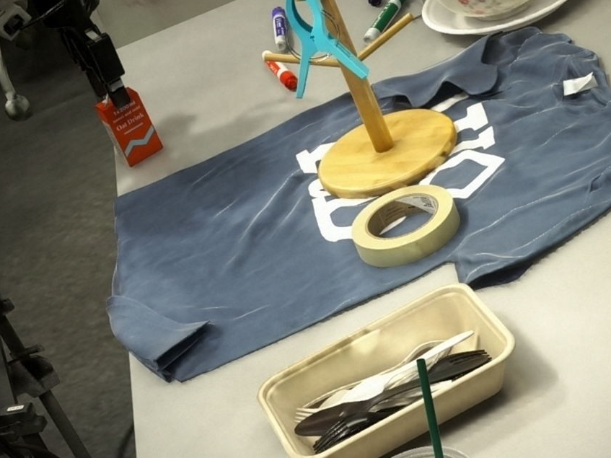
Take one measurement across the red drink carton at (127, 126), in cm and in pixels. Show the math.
Physical span ≈ 5.7 cm
Endpoints: (109, 136), (149, 117)
Span in pixels = √((149 - 109)² + (136 - 117)²) = 44 px
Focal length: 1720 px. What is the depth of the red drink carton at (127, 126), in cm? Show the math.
Depth = focal length · physical span / span in pixels = 1720 · 5.7 / 44 = 222.8 cm
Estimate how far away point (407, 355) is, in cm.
160.3
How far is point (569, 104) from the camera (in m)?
1.901
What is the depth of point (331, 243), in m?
1.836
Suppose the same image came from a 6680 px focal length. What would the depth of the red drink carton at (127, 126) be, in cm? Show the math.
Depth = focal length · physical span / span in pixels = 6680 · 5.7 / 44 = 865.4 cm
